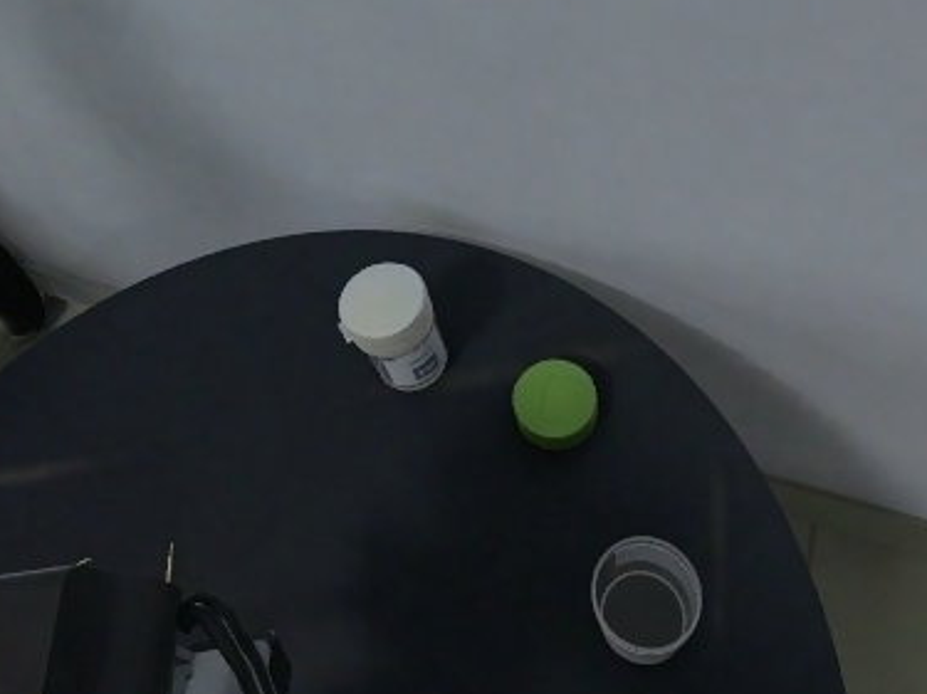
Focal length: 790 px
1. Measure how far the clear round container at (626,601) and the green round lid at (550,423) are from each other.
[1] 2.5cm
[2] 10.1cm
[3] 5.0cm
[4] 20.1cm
[2] 10.1cm
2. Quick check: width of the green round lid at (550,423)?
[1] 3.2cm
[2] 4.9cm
[2] 4.9cm
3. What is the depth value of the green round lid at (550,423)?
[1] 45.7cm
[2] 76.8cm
[1] 45.7cm
